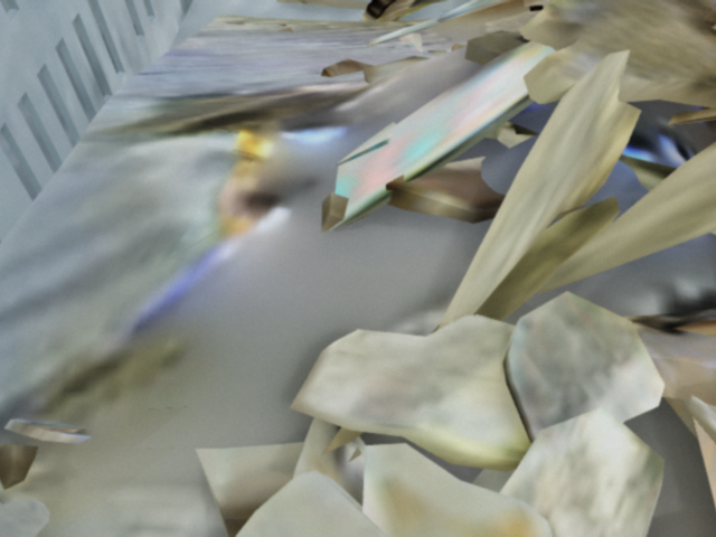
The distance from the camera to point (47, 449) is 102 mm.
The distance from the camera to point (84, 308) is 114 mm.
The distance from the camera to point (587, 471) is 74 mm.
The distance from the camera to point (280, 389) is 100 mm.
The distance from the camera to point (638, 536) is 67 mm.
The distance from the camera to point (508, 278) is 99 mm.
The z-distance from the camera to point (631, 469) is 70 mm.
